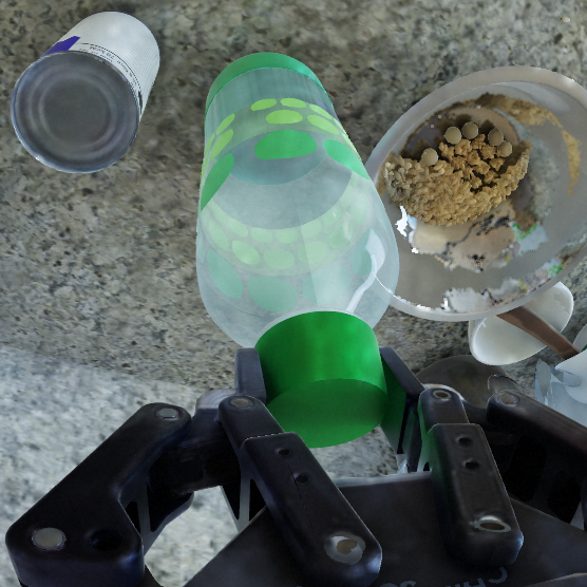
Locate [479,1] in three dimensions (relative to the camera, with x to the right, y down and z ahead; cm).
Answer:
(15.1, -22.0, 31.4)

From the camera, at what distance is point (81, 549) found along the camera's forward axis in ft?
0.22

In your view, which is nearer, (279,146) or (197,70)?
(279,146)

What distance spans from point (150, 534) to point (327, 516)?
48 millimetres

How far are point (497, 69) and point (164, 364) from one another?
0.47m

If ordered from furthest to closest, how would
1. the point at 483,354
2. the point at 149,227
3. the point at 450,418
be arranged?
the point at 483,354, the point at 149,227, the point at 450,418

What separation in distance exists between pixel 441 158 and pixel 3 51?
0.37 meters

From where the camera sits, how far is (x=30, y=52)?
0.974ft

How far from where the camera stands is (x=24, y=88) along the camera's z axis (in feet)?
0.72

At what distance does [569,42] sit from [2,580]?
696 millimetres

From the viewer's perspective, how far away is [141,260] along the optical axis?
0.45 meters

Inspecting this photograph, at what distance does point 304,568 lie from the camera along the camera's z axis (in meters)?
0.07

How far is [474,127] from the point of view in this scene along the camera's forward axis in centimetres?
37.6

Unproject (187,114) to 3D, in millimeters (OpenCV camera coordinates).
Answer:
(-80, -139, 356)

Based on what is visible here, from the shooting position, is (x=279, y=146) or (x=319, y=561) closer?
(x=319, y=561)

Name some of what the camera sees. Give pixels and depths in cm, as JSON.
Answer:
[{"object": "soup can", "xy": [84, 76], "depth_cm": 22.3}, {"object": "green bottle", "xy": [263, 259], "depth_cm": 16.2}]

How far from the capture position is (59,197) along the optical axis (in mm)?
390

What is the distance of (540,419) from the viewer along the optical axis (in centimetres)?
11.3
